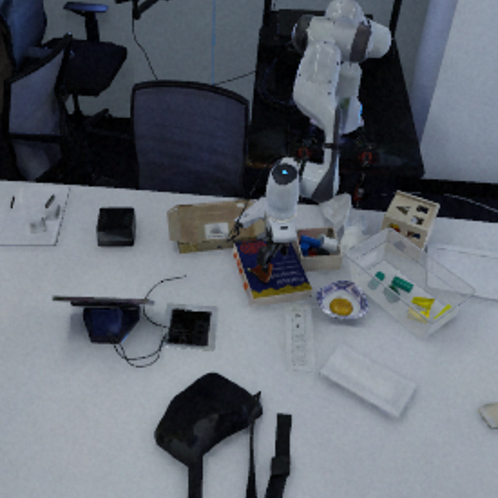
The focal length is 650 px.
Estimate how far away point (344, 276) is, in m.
2.045
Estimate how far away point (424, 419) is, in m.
1.675
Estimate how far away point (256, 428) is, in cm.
165.9
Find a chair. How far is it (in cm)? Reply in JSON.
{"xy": [29, 51], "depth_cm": 310.9}
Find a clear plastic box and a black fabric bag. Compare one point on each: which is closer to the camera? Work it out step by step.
Clear plastic box: at (402, 258), depth ≈ 202.9 cm
Black fabric bag: at (203, 401), depth ≈ 164.5 cm
Depths: 164.5 < 202.9
Closer to the camera: black fabric bag
